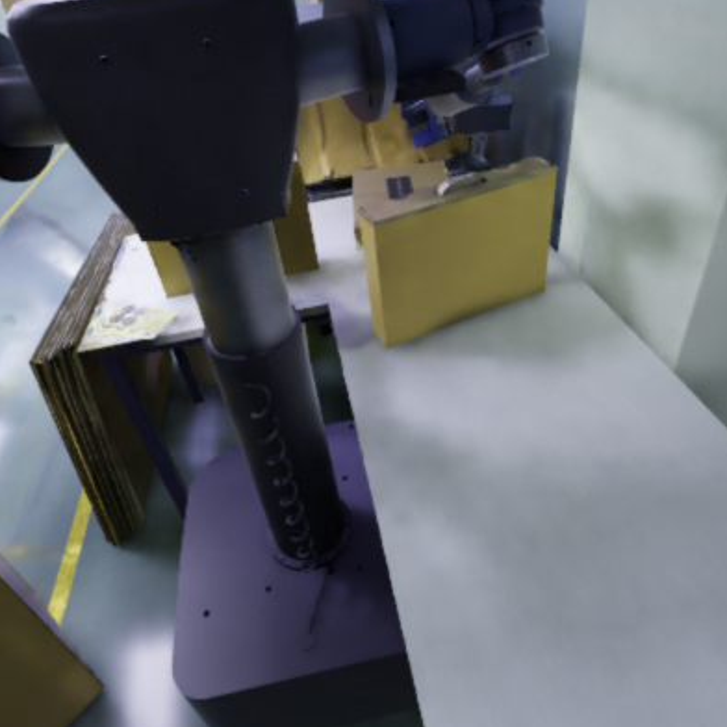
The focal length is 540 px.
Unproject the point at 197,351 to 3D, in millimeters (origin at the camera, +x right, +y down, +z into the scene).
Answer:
(-657, -57, 2143)

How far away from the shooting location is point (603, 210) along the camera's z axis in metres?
1.16

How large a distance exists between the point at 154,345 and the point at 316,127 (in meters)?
0.94

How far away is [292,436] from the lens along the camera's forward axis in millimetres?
948

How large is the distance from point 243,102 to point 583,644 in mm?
766

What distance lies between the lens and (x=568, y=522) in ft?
2.78

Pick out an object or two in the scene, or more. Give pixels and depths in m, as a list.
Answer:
- flat carton (49, 377): 1.293 m
- box (497, 262): 1.161 m

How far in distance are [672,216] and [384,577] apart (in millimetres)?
885

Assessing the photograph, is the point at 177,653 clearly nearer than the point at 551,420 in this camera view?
No

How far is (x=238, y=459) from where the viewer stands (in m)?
1.43

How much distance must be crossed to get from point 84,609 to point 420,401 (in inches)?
48.44

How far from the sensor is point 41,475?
1999 millimetres

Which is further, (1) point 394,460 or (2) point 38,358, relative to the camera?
(2) point 38,358

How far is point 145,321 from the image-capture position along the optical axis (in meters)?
1.35

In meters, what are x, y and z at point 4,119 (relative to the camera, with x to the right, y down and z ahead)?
(-0.407, -0.278, 0.584)

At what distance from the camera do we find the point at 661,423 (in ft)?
3.15

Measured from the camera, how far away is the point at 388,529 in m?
0.87

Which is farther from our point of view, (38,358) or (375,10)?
(38,358)
